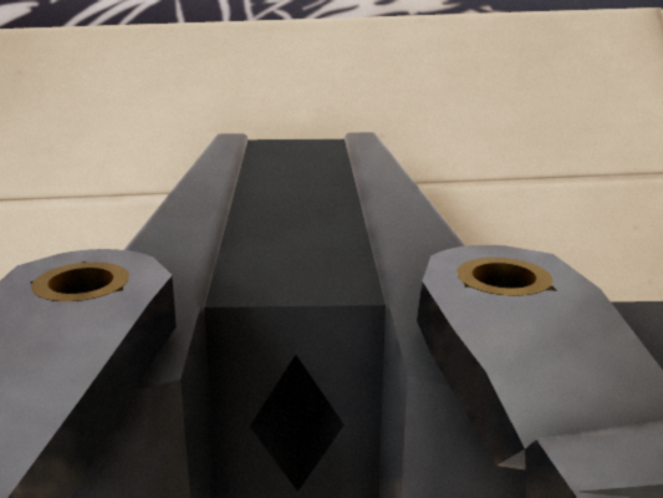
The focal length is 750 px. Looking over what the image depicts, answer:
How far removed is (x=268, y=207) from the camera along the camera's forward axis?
78 mm

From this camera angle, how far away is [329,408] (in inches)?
2.59

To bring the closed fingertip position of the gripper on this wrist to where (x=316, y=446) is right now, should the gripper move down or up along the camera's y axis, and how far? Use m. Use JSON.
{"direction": "down", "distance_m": 0.022}

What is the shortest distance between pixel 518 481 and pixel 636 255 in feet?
0.30

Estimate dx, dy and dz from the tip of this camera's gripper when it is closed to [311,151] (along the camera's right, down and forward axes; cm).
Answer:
(0.2, -0.8, -0.9)

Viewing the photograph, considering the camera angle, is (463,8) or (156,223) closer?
(156,223)

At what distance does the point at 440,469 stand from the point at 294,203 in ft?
0.13

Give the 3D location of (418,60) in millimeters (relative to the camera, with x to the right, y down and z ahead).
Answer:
(17, -37, 148)

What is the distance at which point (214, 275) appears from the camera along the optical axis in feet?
0.20

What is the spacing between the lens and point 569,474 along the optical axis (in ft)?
0.10

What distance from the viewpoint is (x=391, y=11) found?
15.8 centimetres

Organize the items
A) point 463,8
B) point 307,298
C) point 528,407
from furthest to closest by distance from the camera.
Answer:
point 463,8 → point 307,298 → point 528,407

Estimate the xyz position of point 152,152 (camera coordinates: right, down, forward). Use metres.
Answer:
(-0.033, -0.018, 0.137)

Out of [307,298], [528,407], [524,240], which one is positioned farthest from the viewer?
[524,240]

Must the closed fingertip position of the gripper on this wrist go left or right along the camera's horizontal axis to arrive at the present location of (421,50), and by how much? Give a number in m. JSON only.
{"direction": "right", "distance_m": 0.023}

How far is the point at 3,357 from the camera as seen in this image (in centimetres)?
3.8

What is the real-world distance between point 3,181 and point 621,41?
12.3 cm

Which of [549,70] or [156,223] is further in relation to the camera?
[549,70]

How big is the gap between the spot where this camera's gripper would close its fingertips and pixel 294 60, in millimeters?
51

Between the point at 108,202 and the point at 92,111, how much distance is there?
2.0 centimetres

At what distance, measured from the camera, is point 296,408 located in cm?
7.4

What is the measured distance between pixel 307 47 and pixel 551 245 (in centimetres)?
6.1

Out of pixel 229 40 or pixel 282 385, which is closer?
pixel 282 385

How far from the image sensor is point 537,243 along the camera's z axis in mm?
131

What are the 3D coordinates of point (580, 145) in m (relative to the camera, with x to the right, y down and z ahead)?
(0.046, -0.019, 0.141)

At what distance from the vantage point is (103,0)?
0.16m
